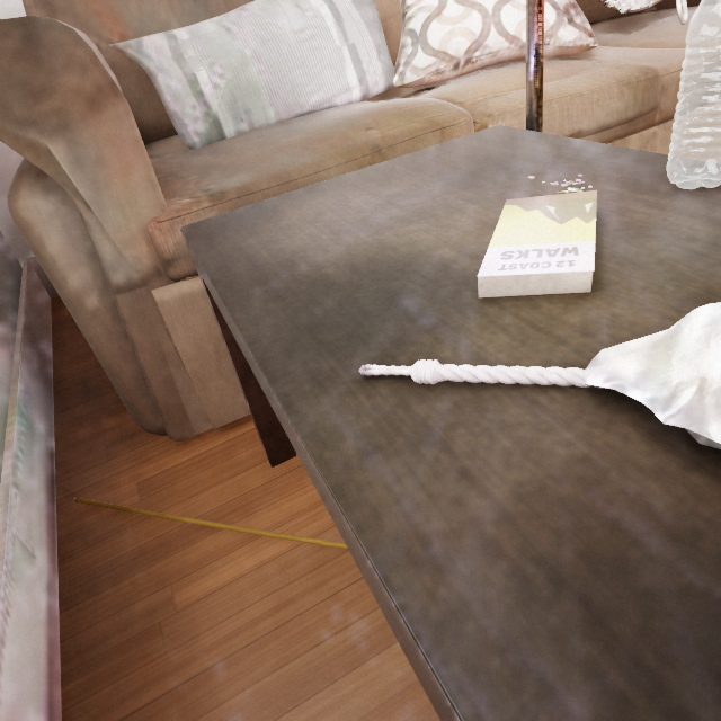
The nearer to the camera, of pixel (359, 679) and the clothes rack at (531, 49), is pixel (359, 679).
The estimated depth of the striped cushion at (303, 50) from the camera is 123.8 cm.
In camera coordinates, pixel (55, 617) has a depth of 78.1 cm.
The distance from the camera to the yellow book at (526, 263) is 43.7 cm.
The estimated depth of pixel (642, 429) from the camera is 29.7 cm.
In this photo, of pixel (213, 495) and pixel (681, 336), the one closer to the camera is pixel (681, 336).
